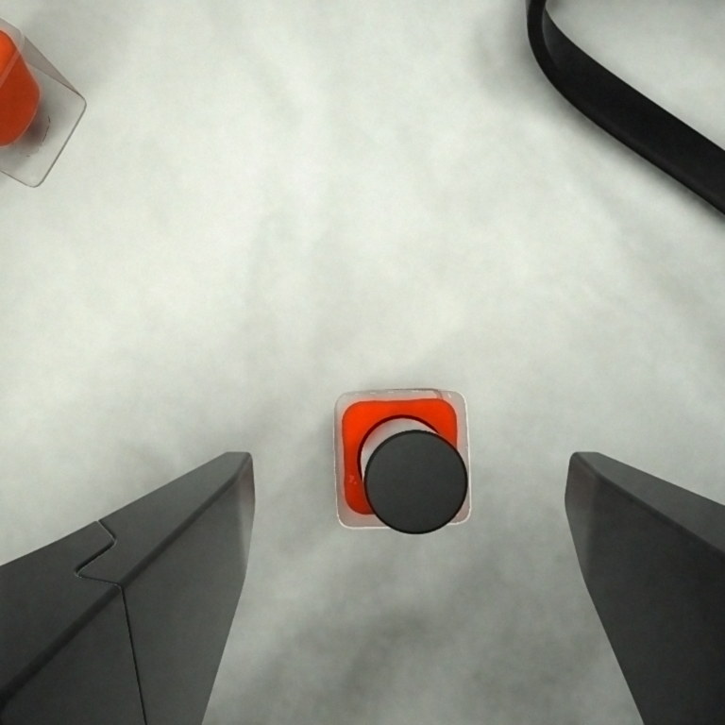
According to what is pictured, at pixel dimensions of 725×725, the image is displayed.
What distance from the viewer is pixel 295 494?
0.690 feet

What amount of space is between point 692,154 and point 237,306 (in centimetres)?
12.1

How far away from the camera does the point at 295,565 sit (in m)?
0.212

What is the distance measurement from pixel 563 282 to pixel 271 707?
132mm

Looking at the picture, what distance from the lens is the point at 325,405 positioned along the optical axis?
20.9cm

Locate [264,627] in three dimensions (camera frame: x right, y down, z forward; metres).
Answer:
(-0.025, 0.067, 0.211)

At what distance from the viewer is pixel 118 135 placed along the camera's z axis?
0.213 metres

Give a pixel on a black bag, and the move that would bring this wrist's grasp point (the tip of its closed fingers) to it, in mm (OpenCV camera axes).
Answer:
[630,116], offset (60, -79, 78)

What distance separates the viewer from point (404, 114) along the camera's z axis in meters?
0.215

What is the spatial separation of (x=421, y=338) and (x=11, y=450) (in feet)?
0.353

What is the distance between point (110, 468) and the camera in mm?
211

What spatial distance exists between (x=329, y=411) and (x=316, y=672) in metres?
0.067

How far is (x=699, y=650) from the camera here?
8.9cm

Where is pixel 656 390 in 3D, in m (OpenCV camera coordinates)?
(0.077, 0.007, 0.217)

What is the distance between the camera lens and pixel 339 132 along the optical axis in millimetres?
211
